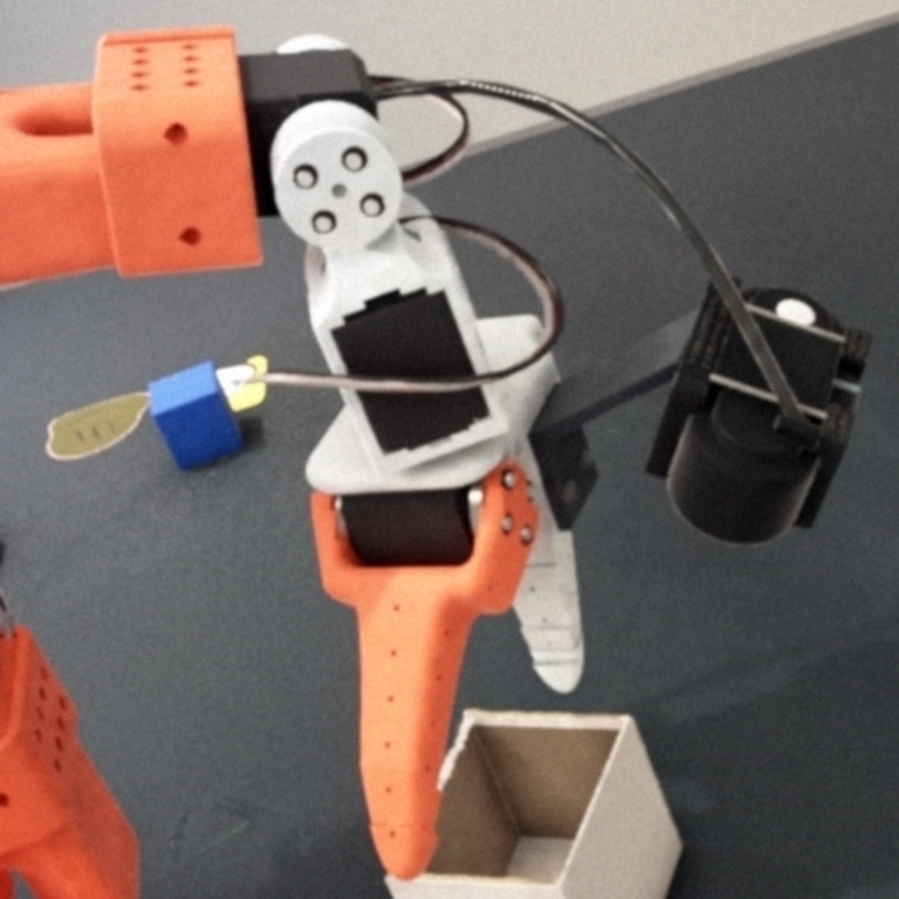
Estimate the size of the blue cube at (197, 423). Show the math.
True size ≈ 4.0 cm
Opposite edges: (178, 373), (211, 459)
Size in the image = √((211 − 178)² + (459 − 373)²) = 92 px
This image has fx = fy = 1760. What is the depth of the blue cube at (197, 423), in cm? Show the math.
Depth = focal length × true size ÷ size in the image = 1760 × 4.0 ÷ 92 = 76.5 cm
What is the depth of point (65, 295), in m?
0.930
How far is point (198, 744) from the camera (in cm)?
58.0
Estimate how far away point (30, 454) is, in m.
0.788
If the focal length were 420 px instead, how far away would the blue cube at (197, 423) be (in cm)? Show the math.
Depth = focal length × true size ÷ size in the image = 420 × 4.0 ÷ 92 = 18.3 cm
